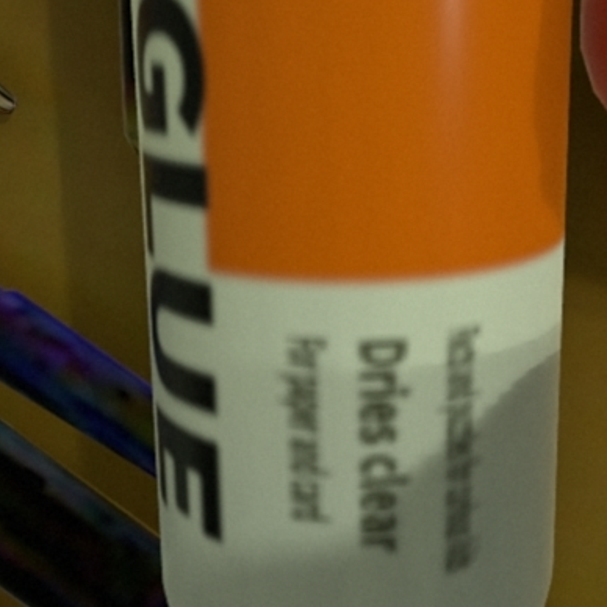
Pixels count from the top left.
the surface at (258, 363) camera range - 7.3 cm
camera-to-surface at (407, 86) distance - 6.5 cm
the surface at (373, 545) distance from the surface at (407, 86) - 3.5 cm
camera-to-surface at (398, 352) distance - 7.1 cm
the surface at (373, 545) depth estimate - 7.5 cm
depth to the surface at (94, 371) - 11.2 cm
